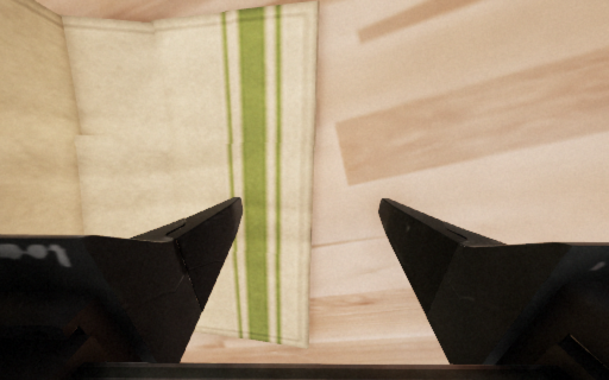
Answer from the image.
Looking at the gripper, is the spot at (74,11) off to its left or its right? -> left
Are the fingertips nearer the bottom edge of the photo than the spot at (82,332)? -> no
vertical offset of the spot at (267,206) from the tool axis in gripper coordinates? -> down 0.7 inches
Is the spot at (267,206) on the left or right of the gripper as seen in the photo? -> left
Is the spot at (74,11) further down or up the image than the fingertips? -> up
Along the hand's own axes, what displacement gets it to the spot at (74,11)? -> left 7.3 inches, up 4.8 inches, forward 3.9 inches
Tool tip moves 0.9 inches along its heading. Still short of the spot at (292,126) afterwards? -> yes
